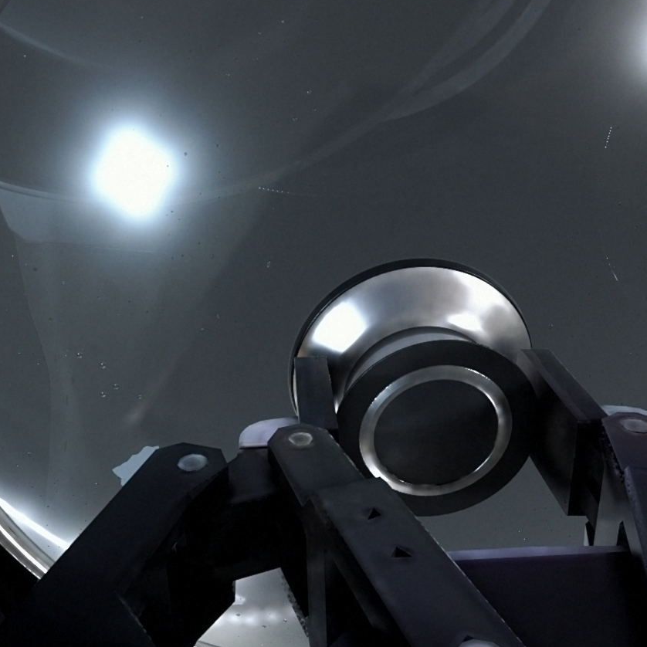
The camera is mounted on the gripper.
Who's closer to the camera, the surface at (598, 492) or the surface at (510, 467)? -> surface at (598, 492)
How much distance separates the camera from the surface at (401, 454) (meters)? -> 0.158
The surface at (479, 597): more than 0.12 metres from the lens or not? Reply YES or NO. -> NO
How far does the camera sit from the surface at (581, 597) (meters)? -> 0.091
